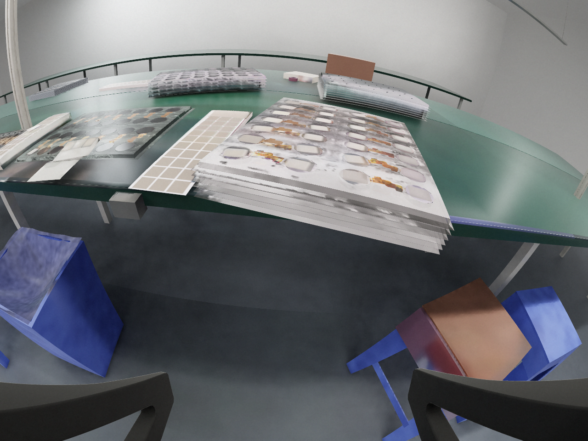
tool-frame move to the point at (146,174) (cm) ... left by 21.4, up by 12.6, forward by 26.2
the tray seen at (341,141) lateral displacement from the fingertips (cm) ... right by 8.0
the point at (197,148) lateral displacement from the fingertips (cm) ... left by 16.4
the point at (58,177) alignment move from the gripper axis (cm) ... left by 37.4, up by 12.7
